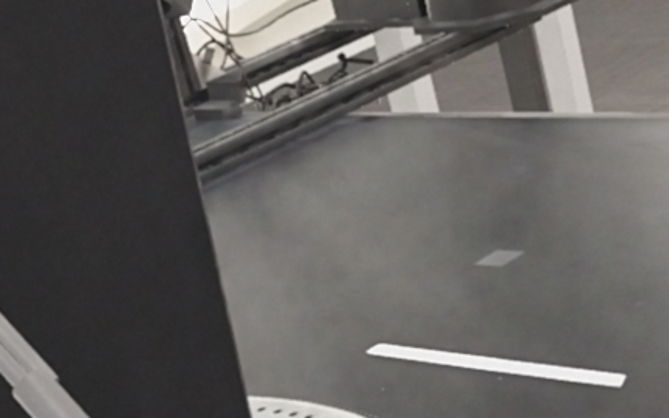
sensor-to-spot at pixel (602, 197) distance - 94.0 centimeters
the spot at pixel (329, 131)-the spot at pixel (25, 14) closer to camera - the spot at pixel (25, 14)
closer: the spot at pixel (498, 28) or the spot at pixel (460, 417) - the spot at pixel (460, 417)
